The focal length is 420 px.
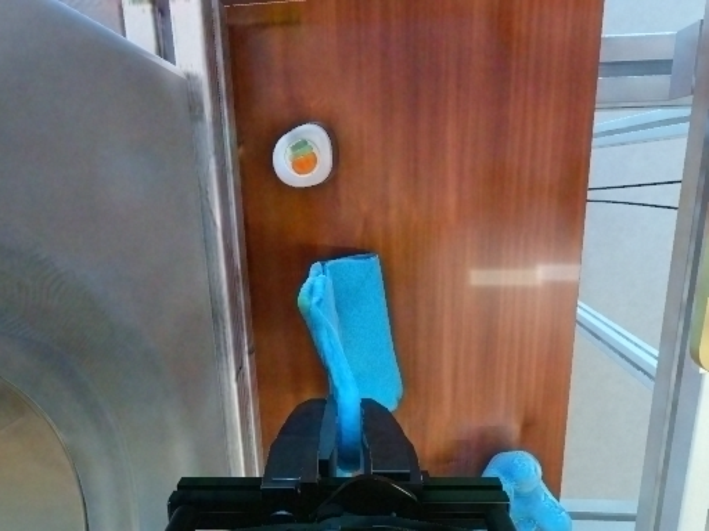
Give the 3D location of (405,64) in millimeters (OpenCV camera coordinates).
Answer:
(28, -112, 233)

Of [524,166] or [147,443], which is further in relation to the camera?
[524,166]

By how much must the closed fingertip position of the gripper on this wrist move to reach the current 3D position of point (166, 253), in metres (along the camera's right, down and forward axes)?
(-0.078, -0.069, 0.010)

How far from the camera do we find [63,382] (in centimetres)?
15.8

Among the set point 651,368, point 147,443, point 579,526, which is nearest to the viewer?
point 147,443

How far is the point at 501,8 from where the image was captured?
22.5 centimetres

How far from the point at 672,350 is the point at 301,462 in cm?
23.2

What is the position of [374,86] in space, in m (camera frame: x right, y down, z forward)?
(0.011, -0.101, 0.237)

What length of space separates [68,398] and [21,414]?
20 mm

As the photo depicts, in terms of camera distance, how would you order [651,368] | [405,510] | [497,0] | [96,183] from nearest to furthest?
1. [405,510]
2. [96,183]
3. [497,0]
4. [651,368]

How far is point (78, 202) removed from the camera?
5.05 inches

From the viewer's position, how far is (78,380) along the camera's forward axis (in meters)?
0.165

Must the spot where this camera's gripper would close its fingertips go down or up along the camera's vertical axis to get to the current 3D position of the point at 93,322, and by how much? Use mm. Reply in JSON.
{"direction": "up", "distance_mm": 44}

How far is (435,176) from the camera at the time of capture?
0.804 ft

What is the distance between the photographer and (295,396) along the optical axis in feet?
0.921

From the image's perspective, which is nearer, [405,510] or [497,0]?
[405,510]

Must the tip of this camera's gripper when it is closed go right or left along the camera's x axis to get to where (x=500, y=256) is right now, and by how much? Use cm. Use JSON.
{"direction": "right", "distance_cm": 9.0}

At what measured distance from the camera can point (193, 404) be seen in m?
0.203

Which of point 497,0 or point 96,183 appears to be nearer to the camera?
point 96,183

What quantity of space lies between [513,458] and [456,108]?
20.8cm

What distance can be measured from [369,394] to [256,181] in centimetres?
14.6

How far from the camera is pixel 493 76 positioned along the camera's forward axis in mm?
232

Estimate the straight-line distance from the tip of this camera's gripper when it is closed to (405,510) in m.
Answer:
0.059

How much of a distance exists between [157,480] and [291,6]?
25.3cm

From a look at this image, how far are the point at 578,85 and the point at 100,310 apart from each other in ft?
0.829

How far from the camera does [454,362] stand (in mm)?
268

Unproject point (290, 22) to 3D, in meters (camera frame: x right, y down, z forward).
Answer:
(-0.036, -0.134, 0.233)
